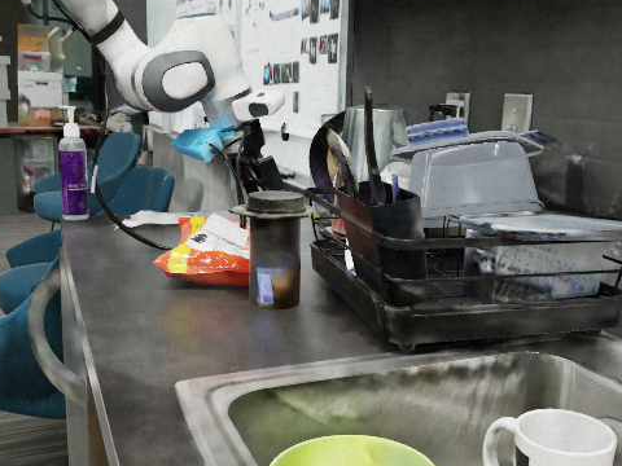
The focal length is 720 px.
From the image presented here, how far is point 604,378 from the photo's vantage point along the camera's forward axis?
26.40 inches

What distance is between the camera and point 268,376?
0.668 metres

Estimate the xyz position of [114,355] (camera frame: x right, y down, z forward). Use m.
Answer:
(-0.192, 0.121, 0.723)

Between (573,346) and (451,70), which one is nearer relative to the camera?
(573,346)

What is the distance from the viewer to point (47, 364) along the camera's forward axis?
0.911 m

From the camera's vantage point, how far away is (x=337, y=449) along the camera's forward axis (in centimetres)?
64.6

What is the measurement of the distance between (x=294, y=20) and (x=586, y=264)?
1715 millimetres

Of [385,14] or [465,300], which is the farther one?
[385,14]

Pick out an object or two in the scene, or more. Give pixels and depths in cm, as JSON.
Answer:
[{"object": "dark cylindrical container", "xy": [275, 244], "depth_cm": 85.9}, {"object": "black spatula", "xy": [375, 180], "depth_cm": 69.2}, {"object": "purple pump bottle", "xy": [68, 170], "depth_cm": 138.3}, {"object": "black dish rack", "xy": [598, 311], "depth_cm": 75.8}]

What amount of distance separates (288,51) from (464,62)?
129.5cm

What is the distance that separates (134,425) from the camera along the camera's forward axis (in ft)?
1.891

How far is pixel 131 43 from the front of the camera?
1.186 metres

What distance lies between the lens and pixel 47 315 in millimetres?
1652

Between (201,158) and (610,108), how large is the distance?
60.6 centimetres

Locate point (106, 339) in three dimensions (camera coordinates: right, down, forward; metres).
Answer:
(-0.212, 0.112, 0.767)

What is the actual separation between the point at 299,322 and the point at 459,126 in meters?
0.297

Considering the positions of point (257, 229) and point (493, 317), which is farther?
point (257, 229)

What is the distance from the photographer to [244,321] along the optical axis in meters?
0.831
